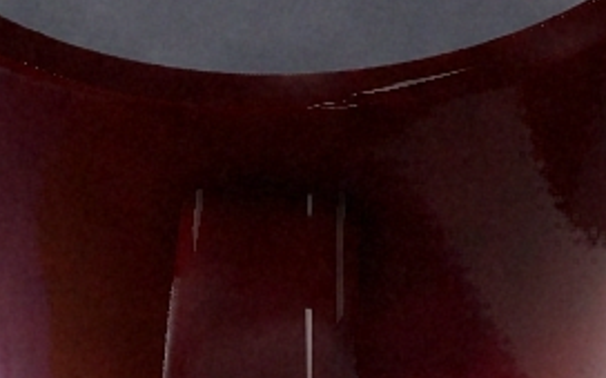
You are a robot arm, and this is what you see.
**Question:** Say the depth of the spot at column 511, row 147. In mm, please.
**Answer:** 107mm.

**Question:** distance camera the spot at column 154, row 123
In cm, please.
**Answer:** 10.1cm.

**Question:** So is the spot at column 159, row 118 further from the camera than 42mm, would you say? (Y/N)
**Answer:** Y.

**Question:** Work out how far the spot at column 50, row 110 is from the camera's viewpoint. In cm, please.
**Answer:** 10.4cm.

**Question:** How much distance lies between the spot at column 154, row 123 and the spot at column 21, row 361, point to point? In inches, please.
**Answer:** 1.9in.

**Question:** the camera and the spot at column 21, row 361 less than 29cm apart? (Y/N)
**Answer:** Y.

